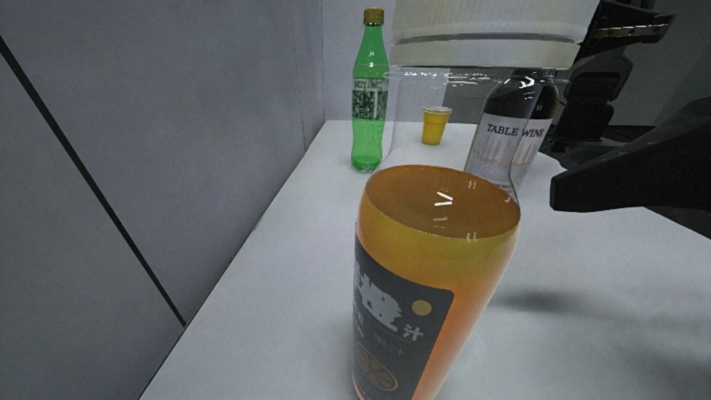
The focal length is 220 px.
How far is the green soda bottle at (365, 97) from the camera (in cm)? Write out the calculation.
Actual size: about 6.0 cm
Edge pixels: (351, 97), (387, 97)
Size in pixels = 387 - 351 = 36 px
Distance = focal length * actual size / size in pixels = 220 * 6.0 / 36 = 36.7 cm
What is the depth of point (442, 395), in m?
0.134
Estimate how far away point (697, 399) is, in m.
0.135
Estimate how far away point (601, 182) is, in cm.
10.9
